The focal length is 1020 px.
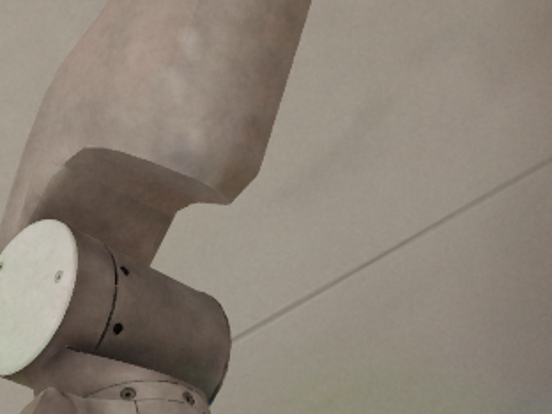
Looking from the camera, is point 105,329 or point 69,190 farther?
point 69,190

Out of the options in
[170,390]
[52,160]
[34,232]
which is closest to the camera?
[170,390]

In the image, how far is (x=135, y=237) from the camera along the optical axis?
1.409 ft

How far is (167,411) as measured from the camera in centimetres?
32.9

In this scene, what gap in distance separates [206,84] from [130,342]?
9.7cm

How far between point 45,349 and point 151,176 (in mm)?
93

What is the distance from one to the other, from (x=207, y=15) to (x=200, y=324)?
0.375 ft

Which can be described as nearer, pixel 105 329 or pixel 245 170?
pixel 105 329

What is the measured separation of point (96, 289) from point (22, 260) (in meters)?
0.037

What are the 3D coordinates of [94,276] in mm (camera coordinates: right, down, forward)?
(-62, 24, 348)

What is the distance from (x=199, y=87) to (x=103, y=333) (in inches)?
3.73

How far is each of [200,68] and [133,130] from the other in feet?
0.109

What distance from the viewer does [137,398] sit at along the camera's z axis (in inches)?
12.97

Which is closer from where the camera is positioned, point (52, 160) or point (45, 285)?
point (45, 285)

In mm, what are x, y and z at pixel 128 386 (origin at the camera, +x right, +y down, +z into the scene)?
(-48, 59, 333)

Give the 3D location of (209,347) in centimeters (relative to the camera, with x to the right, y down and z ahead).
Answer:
(-2.5, 5.2, 38.2)

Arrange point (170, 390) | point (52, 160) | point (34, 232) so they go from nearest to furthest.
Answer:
point (170, 390) → point (34, 232) → point (52, 160)

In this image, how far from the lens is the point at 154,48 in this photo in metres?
0.373

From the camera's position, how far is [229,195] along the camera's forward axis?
15.39 inches

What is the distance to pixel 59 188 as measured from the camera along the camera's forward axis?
15.74 inches

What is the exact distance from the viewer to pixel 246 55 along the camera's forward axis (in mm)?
380

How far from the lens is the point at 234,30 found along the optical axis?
377mm

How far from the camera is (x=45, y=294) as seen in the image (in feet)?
1.135
